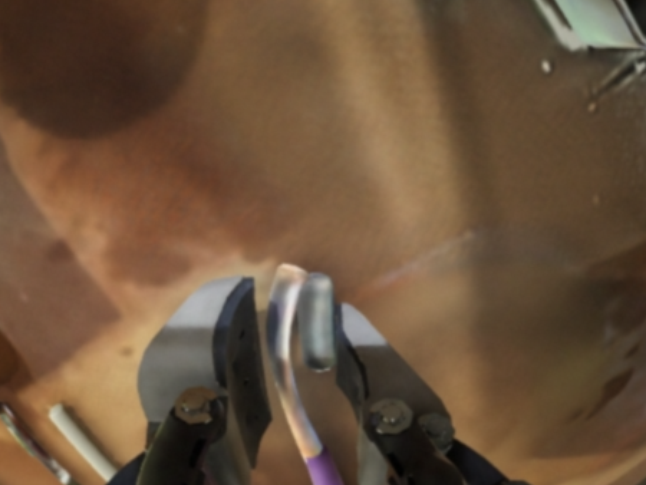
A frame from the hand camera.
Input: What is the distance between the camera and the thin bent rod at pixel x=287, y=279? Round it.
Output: 5 in
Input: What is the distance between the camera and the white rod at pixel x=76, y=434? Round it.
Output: 6 in
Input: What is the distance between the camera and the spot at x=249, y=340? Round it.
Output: 4 in
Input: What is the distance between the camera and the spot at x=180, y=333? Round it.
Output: 3 in
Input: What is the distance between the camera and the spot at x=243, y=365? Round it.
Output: 4 in
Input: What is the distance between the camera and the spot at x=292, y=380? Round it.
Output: 5 in
